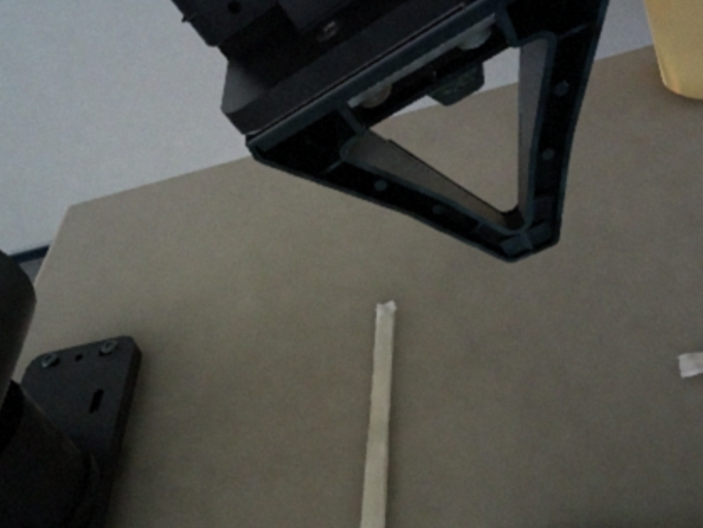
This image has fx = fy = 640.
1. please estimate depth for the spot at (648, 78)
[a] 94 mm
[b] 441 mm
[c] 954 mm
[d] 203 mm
b
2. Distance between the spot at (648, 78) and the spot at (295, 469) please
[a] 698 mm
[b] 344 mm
b
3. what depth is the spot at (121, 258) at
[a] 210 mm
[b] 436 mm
b
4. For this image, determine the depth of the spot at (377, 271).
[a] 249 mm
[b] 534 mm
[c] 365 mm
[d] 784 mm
c
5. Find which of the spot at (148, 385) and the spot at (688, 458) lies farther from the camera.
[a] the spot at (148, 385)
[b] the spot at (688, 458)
a
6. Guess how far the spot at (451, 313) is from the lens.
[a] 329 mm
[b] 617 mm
a
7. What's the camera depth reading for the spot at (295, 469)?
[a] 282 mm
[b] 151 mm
a
